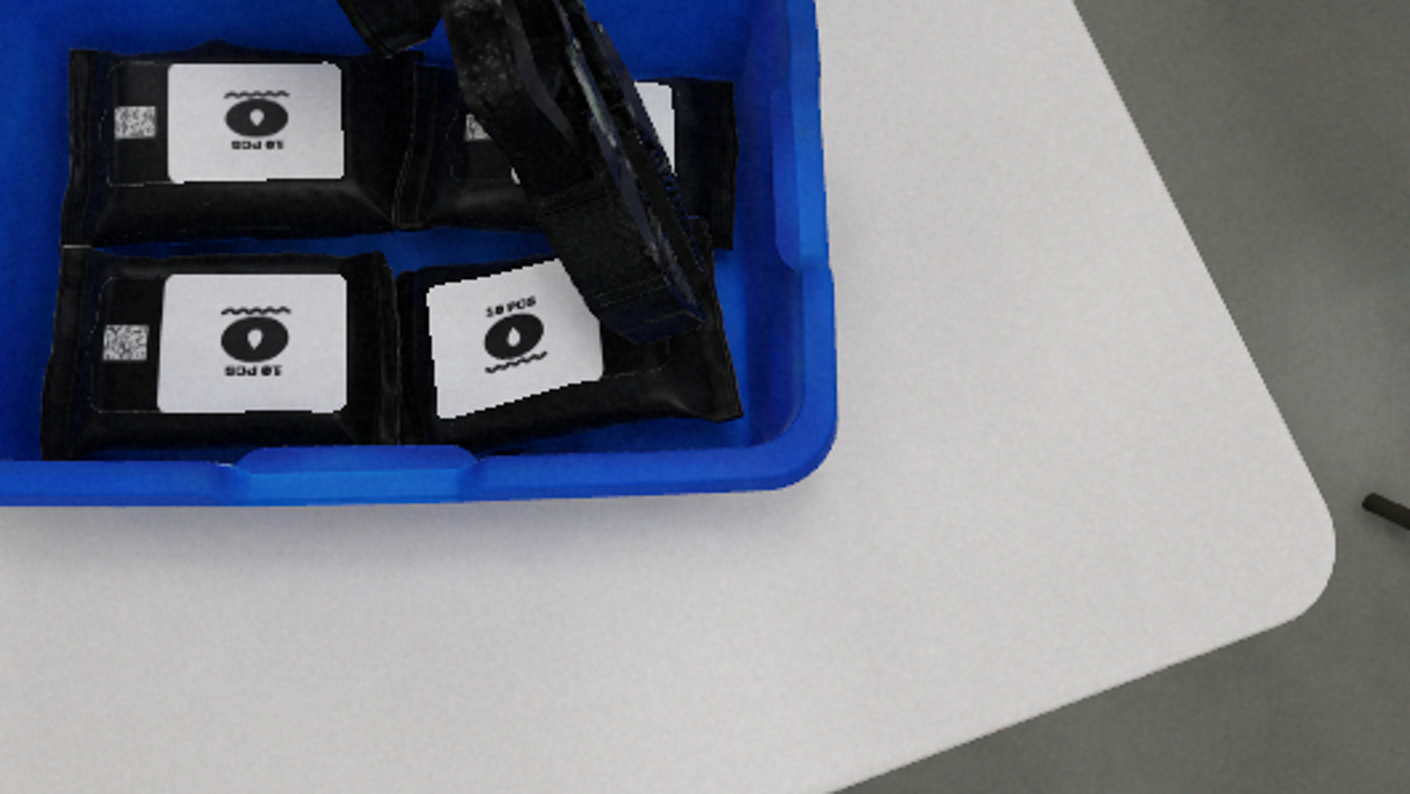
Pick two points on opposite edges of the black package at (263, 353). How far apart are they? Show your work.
Real size ≈ 12.5 cm
Opposite edges: (51, 353), (399, 353)
Apparent size = 399 - 51 = 348 px
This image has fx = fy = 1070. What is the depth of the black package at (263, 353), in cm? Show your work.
Depth = focal length · real size / apparent size = 1070 · 12.5 / 348 = 38.4 cm
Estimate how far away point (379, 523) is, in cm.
41.7
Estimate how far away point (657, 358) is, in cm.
38.6
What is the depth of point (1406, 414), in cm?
130.5
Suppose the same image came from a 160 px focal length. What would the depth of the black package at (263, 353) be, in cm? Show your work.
Depth = focal length · real size / apparent size = 160 · 12.5 / 348 = 5.7 cm
